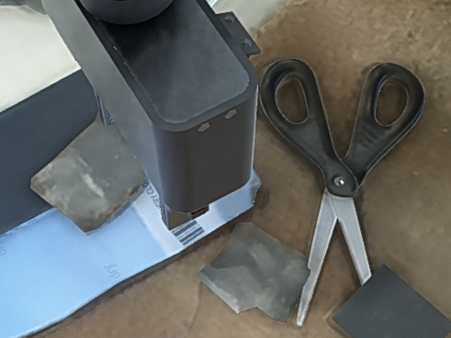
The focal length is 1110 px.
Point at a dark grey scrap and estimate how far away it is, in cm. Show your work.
Position in the image: (248, 279)
Edge pixels: (220, 252), (299, 301)
Span in the image = √((299 − 220)² + (301 − 252)²) = 93 px
Physical span ≈ 5.2 cm
Distance = focal length × physical span / span in the image = 1110 × 5.2 / 93 = 62.1 cm
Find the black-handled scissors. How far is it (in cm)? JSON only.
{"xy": [309, 136], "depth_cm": 65.4}
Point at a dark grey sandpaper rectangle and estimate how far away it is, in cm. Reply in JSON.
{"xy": [402, 328], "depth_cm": 59.8}
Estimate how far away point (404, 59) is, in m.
0.686
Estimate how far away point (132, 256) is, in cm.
62.5
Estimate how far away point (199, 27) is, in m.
0.441
